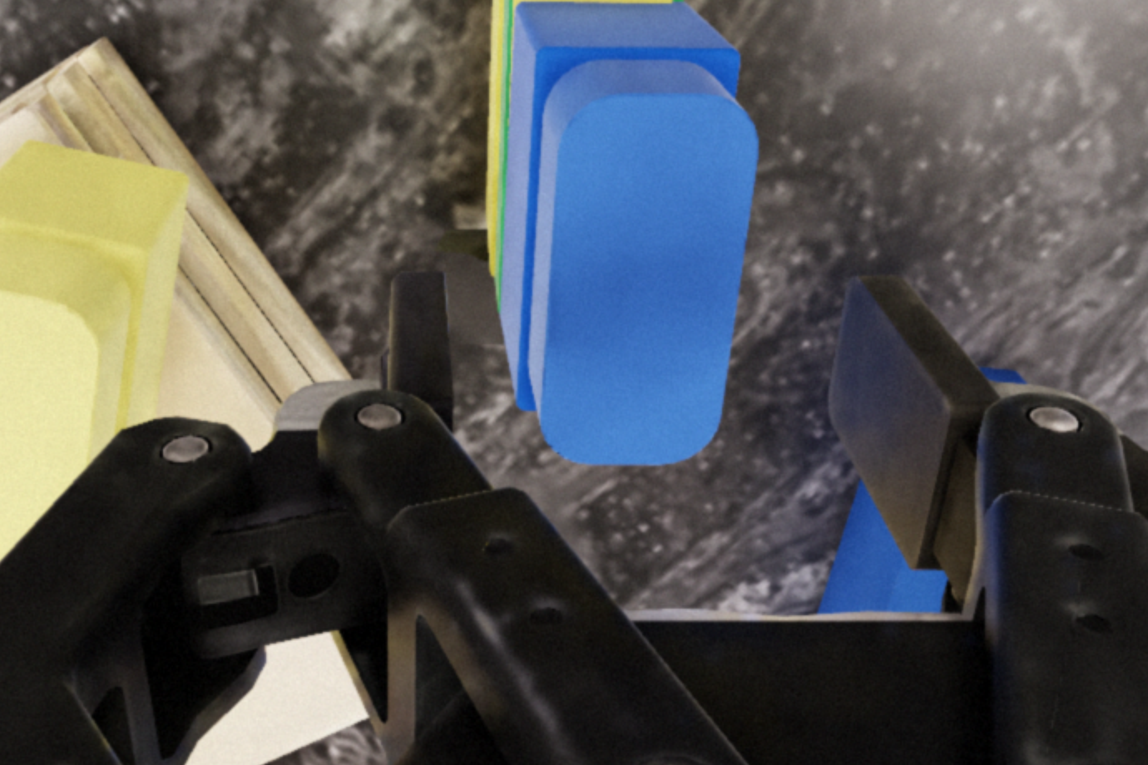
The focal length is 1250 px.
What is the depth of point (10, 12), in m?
0.283
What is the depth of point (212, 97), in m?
0.291
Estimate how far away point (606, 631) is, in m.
0.087
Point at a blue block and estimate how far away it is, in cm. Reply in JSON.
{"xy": [679, 145], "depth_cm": 17.6}
